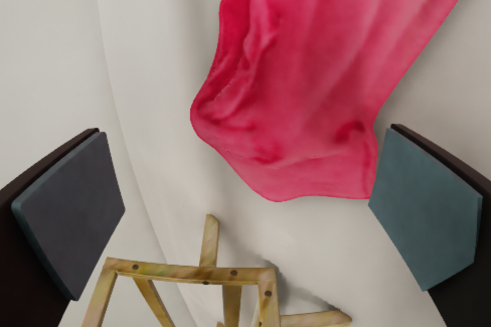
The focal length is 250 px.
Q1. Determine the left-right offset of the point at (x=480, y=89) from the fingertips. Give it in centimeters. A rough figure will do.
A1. 12 right

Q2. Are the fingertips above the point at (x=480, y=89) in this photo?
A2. no

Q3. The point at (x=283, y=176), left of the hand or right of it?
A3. right

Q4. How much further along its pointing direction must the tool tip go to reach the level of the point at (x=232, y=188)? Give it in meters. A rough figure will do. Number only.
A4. 0.16

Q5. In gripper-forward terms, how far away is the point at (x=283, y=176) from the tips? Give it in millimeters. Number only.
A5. 81

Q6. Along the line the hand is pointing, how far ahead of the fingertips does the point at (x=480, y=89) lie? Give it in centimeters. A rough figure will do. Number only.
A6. 2

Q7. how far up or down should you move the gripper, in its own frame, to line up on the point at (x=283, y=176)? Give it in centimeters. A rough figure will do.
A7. 5 down

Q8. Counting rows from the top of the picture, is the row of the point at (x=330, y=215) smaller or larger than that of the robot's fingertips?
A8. larger

